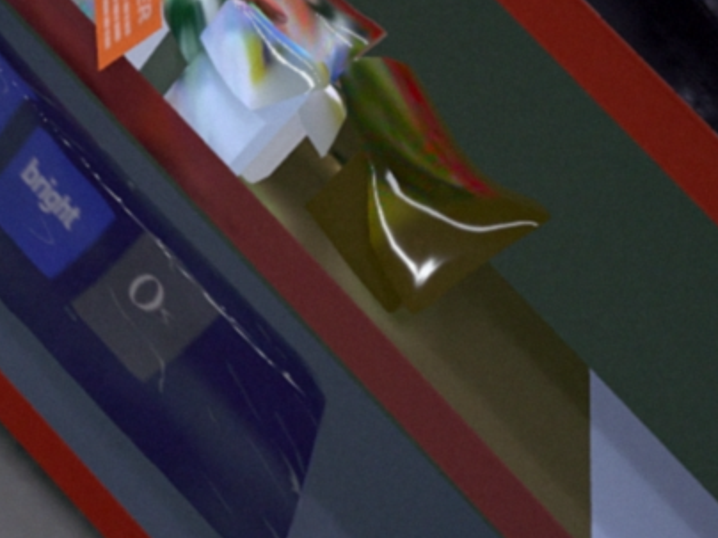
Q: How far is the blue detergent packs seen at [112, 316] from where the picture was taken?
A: about 0.821 m
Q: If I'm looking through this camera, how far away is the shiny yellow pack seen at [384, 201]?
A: about 0.839 m
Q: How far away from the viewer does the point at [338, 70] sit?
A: about 0.832 m
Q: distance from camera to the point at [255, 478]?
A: about 0.816 m
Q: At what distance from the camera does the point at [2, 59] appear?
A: about 0.834 m
